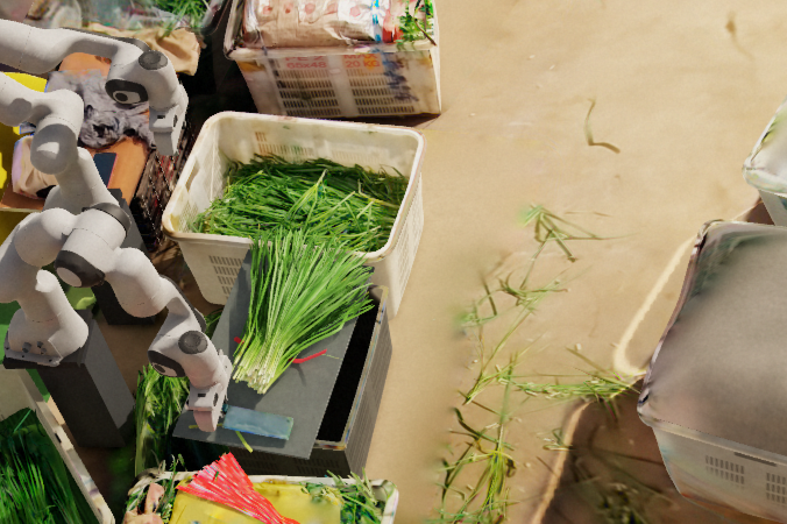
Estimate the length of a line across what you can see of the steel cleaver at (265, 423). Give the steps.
Physical size: about 17.6 cm
Opposite edges: (226, 416), (291, 429)
Size in the image = sqrt((291 - 226)^2 + (429 - 416)^2) = 66 px
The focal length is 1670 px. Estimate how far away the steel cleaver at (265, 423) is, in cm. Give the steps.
Depth = focal length * physical size / size in the image = 1670 * 17.6 / 66 = 445.3 cm
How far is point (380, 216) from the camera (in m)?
4.777
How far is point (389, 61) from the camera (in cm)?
503.2
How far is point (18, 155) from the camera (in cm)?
495.3
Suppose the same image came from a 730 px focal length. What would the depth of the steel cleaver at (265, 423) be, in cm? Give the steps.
Depth = focal length * physical size / size in the image = 730 * 17.6 / 66 = 194.7 cm
